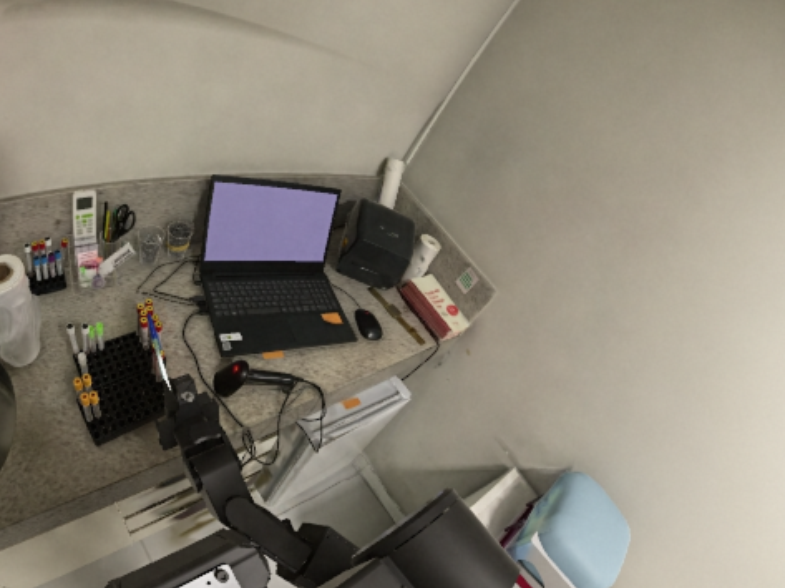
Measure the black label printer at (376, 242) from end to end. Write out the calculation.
Real size ≈ 23.3 cm
Edges: (361, 282), (390, 209)
Size in the image = √((390 − 361)² + (282 − 209)²) = 79 px
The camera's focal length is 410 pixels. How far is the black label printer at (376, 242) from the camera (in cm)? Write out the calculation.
Depth = focal length × real size / size in the image = 410 × 23.3 / 79 = 120.9 cm
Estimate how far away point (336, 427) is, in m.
1.184
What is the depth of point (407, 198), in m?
1.348
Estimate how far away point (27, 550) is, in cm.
42.8
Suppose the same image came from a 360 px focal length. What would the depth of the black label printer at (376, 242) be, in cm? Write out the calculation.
Depth = focal length × real size / size in the image = 360 × 23.3 / 79 = 106.2 cm
